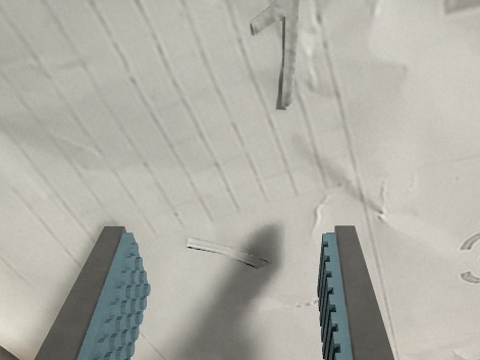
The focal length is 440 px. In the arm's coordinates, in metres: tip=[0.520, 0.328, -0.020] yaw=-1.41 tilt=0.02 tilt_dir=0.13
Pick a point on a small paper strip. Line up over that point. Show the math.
Small paper strip: at (228, 250)
Going straight down, the gripper lands at: (240, 180)
Gap right in the picture ≈ -0.006 m
Gap up in the picture ≈ -0.028 m
Picture right, in the arm's axes = (cos(yaw), sin(yaw)) = (cos(-1.41), sin(-1.41)) = (0.160, -0.987)
Picture up, in the arm's axes = (-sin(yaw), cos(yaw)) = (0.987, 0.160)
Move = gap right * picture right + gap up * picture up = -0.006 * (0.160, -0.987) + (-0.028) * (0.987, 0.160) = (-0.029, 0.001) m
Target = tip + move = (0.520, 0.328) + (-0.029, 0.001) = (0.491, 0.329) m
Length of the move = sqrt((-0.029)^2 + 0.001^2) = 0.029 m
Already lined up (within 0.02 m)? 0.029 >= 0.02, so no
